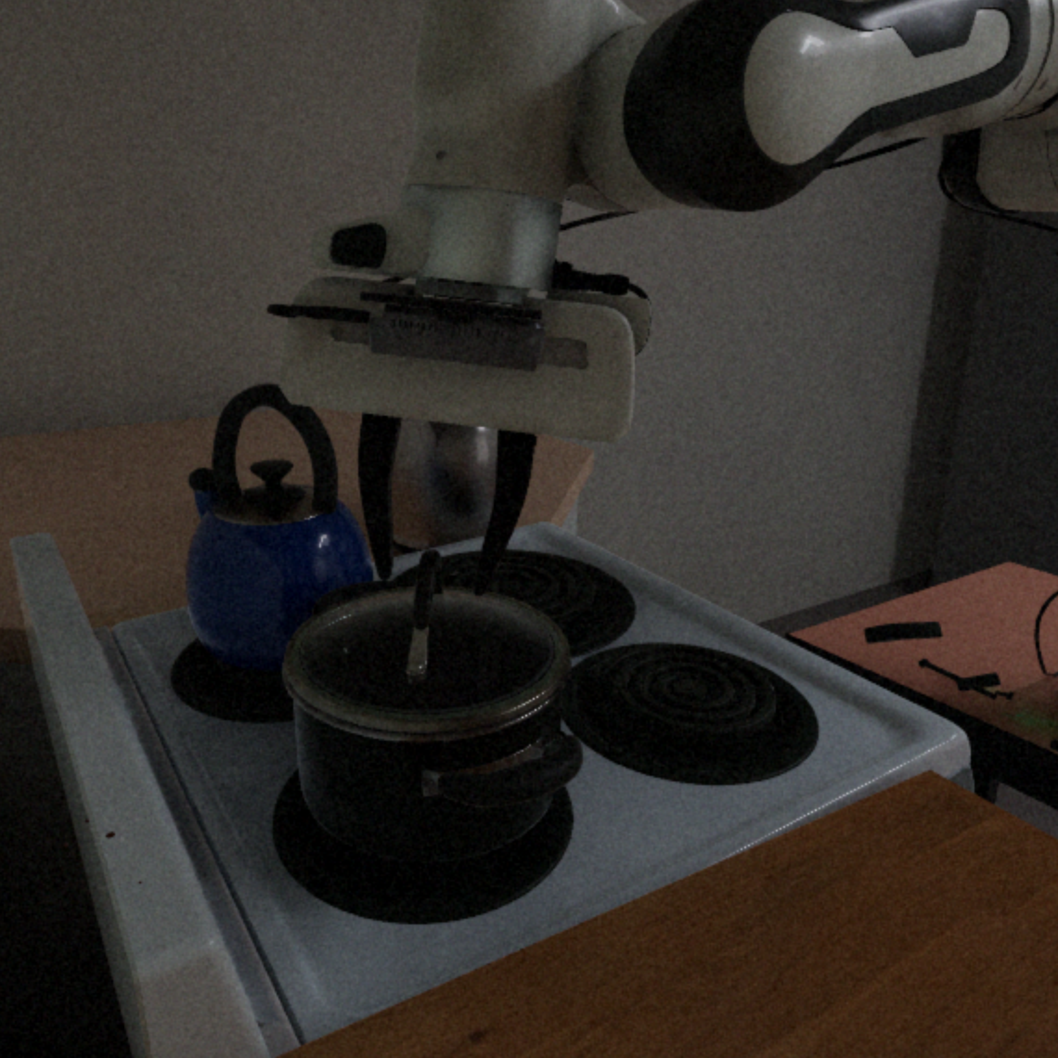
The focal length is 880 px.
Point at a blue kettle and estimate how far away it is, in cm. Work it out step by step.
Location: (234, 554)
Opposite edges: (187, 556), (343, 501)
Size in the image = √((343 − 187)² + (556 − 501)²) = 165 px
True size ≈ 13.2 cm
Distance = focal length × true size ÷ size in the image = 880 × 13.2 ÷ 165 = 70.4 cm
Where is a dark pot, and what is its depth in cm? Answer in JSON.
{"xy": [381, 791], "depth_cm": 48.8}
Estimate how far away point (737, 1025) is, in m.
0.395
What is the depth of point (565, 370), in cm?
48.2
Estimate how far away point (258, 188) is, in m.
1.828
